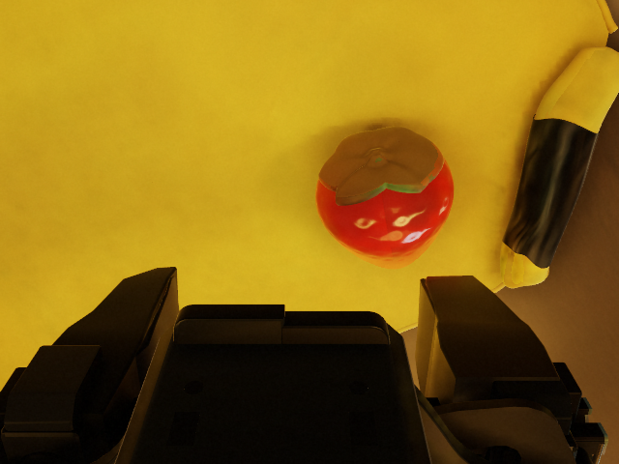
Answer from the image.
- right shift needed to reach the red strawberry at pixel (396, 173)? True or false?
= true
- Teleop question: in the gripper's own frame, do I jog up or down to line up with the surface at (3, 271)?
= down
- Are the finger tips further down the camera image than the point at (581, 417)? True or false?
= false
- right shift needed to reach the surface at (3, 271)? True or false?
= false
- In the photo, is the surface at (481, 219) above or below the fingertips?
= above
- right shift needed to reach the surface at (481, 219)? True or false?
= true
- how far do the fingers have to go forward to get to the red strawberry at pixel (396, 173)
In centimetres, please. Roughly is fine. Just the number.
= 4
